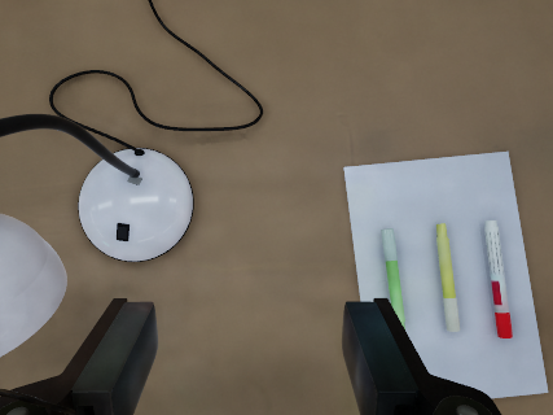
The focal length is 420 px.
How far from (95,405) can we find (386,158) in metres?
0.491

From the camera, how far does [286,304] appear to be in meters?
0.519

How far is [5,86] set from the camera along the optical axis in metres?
0.537

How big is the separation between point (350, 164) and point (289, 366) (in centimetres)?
26.1

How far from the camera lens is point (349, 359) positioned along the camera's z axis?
0.133m

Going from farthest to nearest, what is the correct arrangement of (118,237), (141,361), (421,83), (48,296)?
(421,83) > (118,237) > (48,296) > (141,361)

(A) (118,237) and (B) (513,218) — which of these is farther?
(B) (513,218)

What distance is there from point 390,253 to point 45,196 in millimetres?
433

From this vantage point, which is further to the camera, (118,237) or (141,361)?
(118,237)

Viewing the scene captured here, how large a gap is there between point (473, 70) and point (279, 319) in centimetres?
41.0

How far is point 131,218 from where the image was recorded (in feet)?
1.592

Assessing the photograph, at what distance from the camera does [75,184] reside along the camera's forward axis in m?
0.526

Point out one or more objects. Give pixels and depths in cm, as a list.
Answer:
- red-capped white pen [494,269]: 51.9 cm
- yellow highlighter [446,276]: 51.5 cm

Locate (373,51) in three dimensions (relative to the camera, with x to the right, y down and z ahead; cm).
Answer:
(12.8, -20.6, 56.2)

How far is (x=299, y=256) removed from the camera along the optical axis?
527mm

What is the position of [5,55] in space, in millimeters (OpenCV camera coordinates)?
(-354, -199, 542)

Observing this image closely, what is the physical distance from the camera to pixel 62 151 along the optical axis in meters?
0.530

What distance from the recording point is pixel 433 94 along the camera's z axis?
0.558 metres
